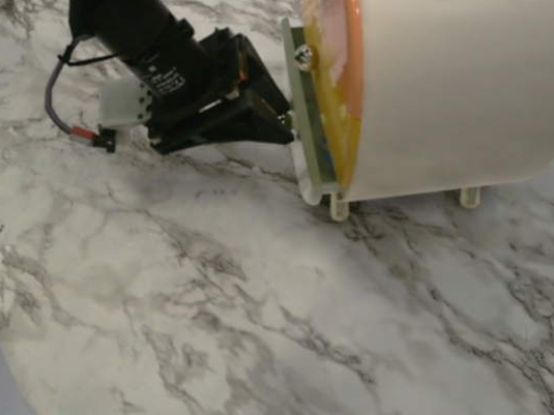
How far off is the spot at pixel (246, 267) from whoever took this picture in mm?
roughly 540 millimetres

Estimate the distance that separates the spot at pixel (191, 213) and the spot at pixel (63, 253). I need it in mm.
roughly 127 millimetres

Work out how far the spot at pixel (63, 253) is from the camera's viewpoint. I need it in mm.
roughly 549 millimetres

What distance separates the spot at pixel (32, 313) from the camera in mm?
roughly 513 millimetres

